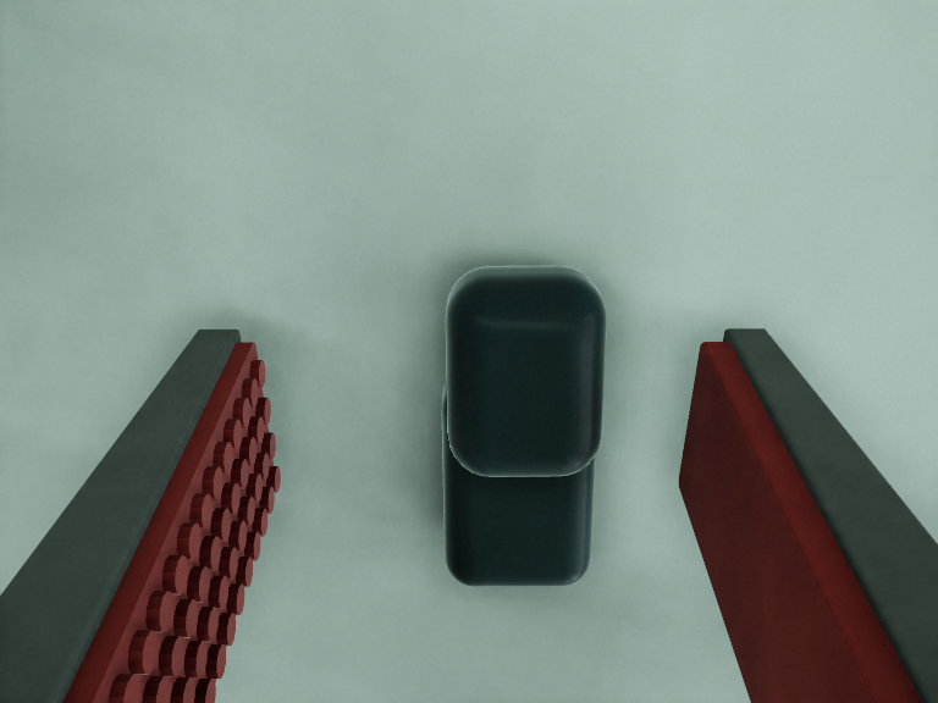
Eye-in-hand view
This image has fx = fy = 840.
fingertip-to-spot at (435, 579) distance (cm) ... 4
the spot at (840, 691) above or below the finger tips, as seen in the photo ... below
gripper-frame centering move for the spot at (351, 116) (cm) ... left by 2; up by 3
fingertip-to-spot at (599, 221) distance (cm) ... 3
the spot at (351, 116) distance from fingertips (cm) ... 4
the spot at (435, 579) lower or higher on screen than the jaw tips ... lower
